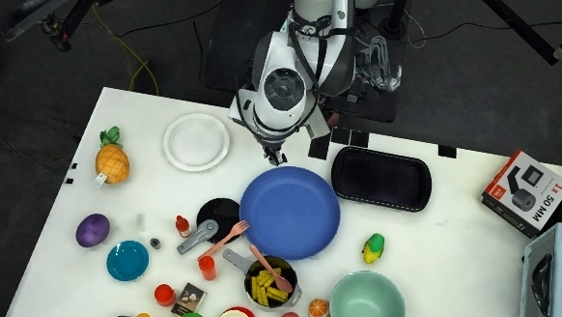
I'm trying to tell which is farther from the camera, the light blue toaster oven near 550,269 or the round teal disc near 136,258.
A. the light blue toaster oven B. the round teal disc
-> B
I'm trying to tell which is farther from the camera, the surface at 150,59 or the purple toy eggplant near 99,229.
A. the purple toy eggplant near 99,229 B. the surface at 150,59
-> B
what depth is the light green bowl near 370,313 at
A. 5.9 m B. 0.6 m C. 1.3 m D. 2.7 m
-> C
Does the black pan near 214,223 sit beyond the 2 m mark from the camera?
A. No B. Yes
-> A
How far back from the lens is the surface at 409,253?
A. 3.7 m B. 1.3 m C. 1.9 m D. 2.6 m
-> B
